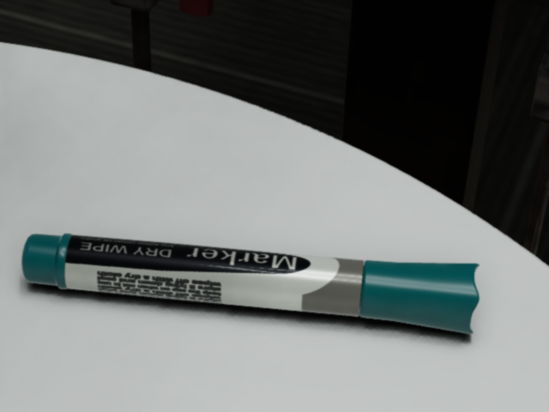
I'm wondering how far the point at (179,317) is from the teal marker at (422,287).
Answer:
70mm
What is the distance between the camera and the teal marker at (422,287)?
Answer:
411mm
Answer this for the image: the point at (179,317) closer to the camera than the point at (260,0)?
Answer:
yep
